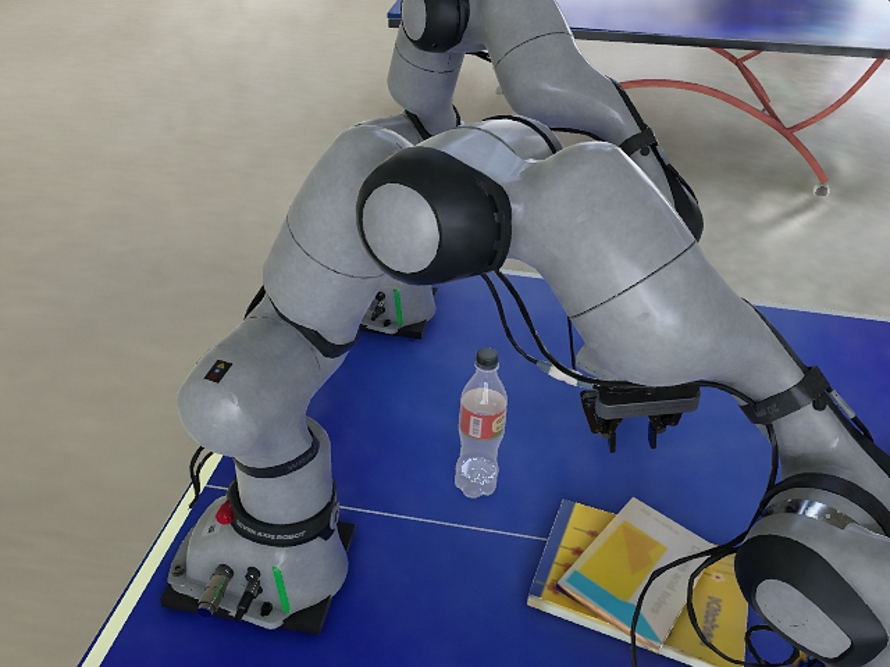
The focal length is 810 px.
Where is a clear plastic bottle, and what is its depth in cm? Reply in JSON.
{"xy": [488, 410], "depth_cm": 109.9}
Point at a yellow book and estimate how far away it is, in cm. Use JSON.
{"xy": [565, 545], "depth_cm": 110.1}
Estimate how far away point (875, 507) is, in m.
0.62
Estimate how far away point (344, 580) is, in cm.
104.7
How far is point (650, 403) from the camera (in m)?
0.96
